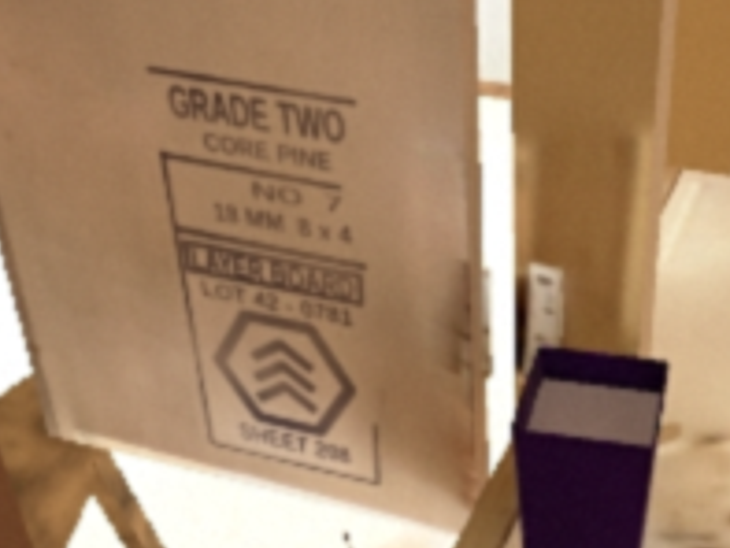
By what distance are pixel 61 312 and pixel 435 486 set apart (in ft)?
0.974

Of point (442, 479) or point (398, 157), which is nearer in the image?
point (398, 157)

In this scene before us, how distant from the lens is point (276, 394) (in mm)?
764

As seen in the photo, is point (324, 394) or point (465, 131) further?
point (324, 394)

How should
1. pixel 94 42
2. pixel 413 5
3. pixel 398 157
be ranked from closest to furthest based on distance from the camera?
pixel 413 5
pixel 398 157
pixel 94 42

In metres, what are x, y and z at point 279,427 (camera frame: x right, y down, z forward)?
(-0.057, 0.109, 0.780)

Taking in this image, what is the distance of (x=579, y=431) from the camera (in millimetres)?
556

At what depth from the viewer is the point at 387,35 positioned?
576mm

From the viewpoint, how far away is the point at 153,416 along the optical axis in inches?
32.89

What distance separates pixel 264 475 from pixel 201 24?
346 mm

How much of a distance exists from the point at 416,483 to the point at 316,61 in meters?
0.306

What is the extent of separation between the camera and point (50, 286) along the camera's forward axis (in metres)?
0.808

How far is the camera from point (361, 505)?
2.580 ft

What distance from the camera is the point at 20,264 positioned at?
0.809 m

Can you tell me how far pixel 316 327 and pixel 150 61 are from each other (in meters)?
0.192

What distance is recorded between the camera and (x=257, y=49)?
620 millimetres

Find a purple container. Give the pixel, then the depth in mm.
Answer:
(591, 479), 533 mm

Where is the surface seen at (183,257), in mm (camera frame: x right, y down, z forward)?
(-115, -11, 733)
